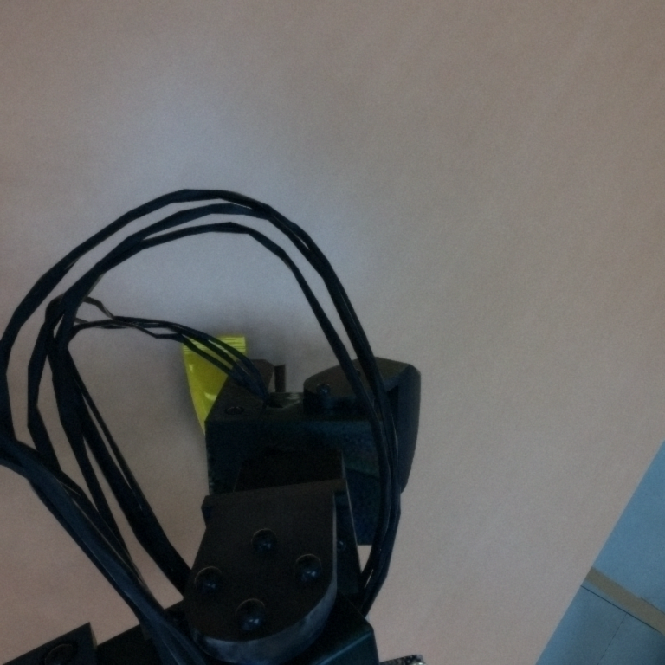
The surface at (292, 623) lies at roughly 6 centimetres from the camera.
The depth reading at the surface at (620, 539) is 171 centimetres.
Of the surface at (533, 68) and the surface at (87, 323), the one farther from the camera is the surface at (533, 68).
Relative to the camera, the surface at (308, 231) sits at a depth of 17 centimetres.
